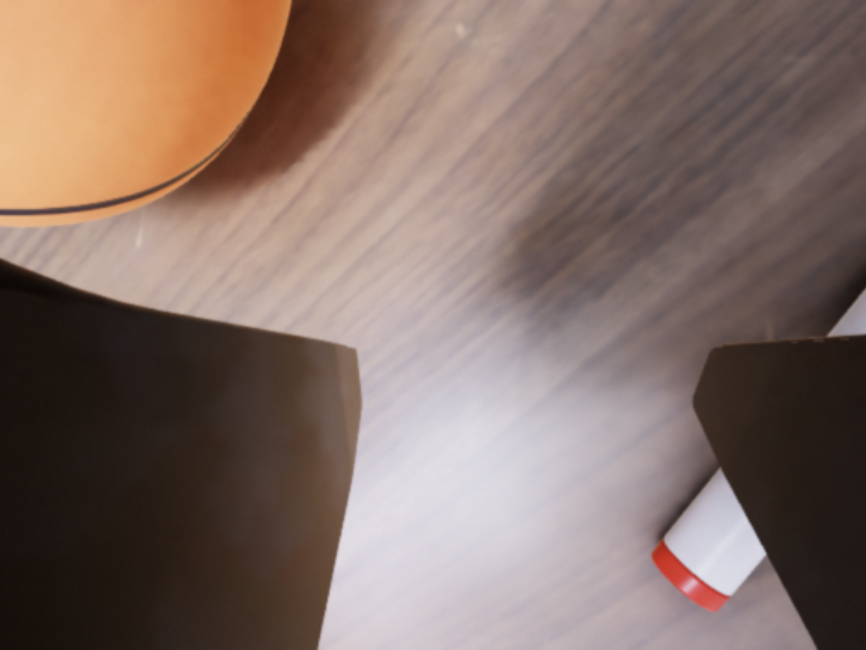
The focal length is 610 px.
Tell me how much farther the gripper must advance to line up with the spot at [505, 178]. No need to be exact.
I'd say 7 centimetres.
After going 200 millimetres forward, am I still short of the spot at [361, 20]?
No
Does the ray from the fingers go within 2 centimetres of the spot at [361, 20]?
No
